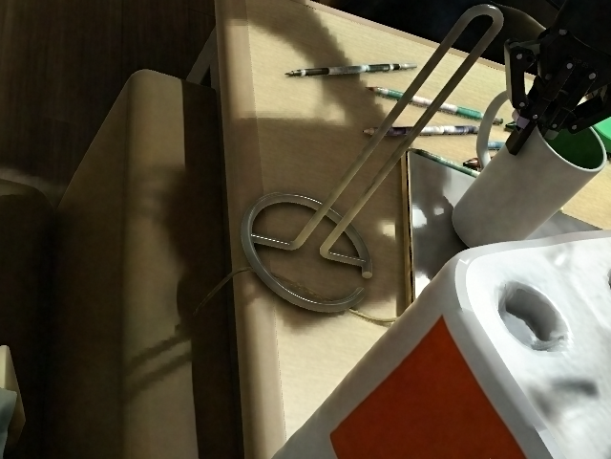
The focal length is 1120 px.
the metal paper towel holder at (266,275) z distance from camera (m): 1.00
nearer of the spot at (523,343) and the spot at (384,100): spot at (523,343)
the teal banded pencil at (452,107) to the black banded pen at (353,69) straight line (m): 0.13
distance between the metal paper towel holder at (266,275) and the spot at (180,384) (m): 0.12
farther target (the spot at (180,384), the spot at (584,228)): spot at (584,228)
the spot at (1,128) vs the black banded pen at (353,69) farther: spot at (1,128)
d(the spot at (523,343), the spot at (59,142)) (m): 1.52
